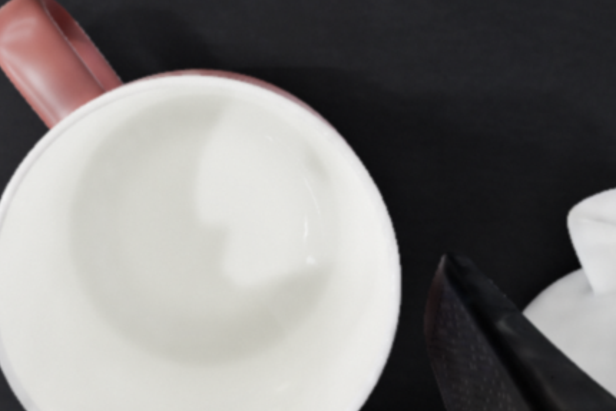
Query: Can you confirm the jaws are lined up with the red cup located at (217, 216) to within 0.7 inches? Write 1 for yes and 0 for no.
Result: 0
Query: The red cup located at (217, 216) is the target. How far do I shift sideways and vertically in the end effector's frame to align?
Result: right by 0.1 inches, down by 1.1 inches
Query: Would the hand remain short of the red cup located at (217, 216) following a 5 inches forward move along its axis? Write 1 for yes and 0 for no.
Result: 0
